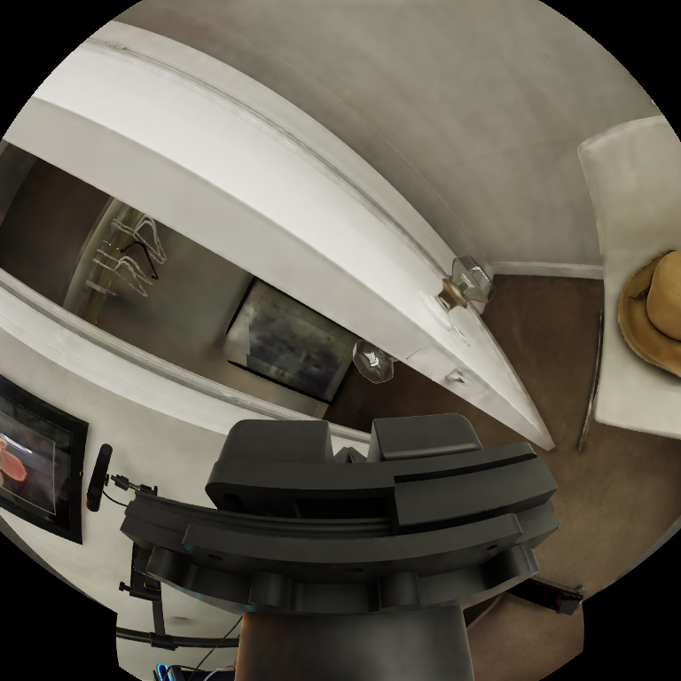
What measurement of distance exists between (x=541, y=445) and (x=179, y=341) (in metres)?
1.626

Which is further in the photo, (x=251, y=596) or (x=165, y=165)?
(x=165, y=165)

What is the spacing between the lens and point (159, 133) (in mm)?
95

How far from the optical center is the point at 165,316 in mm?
1221

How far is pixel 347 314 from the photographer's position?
17.1 centimetres

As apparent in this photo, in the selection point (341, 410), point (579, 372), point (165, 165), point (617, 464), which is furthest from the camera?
point (341, 410)

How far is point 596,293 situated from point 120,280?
7.239 feet

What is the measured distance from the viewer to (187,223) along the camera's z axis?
0.374 ft

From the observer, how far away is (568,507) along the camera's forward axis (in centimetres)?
56.0

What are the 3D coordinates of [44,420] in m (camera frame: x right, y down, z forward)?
(-0.754, 0.205, 0.371)

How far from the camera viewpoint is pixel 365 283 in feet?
0.509

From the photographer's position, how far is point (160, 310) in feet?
3.942

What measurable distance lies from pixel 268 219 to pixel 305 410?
5.687 ft

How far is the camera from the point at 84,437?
1.434 feet

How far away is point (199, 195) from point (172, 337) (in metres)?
1.421

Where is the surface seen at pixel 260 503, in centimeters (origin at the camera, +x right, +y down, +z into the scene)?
(-1.3, 2.7, 3.8)

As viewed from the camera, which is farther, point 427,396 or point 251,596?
point 427,396
